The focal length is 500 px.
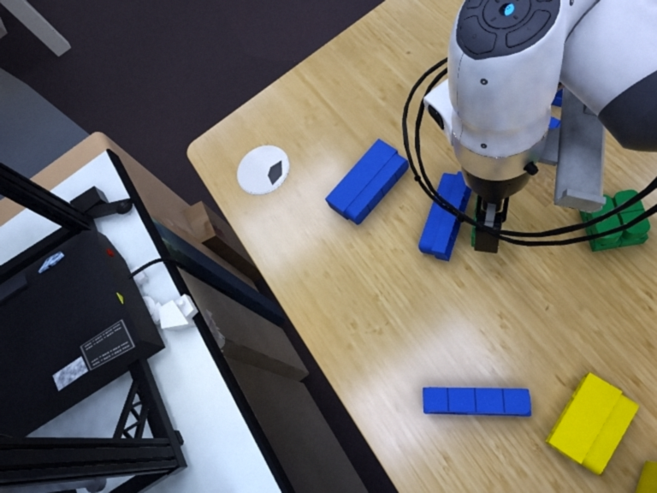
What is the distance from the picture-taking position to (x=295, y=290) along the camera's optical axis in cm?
74.3

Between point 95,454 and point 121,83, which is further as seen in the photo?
point 121,83

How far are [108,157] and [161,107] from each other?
4.147 ft

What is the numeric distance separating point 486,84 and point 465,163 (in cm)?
13.2

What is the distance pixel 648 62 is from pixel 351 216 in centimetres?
43.9

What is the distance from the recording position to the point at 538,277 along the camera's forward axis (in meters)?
0.66

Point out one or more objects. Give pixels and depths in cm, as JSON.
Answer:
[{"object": "white prints", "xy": [176, 311], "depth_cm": 71.2}, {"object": "yellow block", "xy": [594, 402], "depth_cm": 56.4}, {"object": "white disc", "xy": [254, 169], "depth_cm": 83.9}, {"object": "black block", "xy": [94, 200], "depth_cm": 82.4}, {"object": "blue narrow block", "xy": [500, 406], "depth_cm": 58.0}]

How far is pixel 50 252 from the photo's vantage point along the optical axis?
78.5cm

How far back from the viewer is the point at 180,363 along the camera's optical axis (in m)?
0.71

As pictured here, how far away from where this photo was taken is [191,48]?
6.954ft

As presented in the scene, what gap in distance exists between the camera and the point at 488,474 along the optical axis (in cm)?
59.4

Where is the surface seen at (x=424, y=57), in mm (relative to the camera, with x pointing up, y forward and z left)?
(316, 832, -161)

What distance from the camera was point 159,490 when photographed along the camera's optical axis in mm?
649

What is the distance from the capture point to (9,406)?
662 millimetres

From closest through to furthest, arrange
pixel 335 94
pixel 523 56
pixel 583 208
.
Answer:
pixel 523 56 < pixel 583 208 < pixel 335 94

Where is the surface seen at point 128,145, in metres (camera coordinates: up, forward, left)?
(0.411, 2.014, 0.810)

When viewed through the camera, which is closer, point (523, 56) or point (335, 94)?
point (523, 56)

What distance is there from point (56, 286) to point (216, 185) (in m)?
0.29
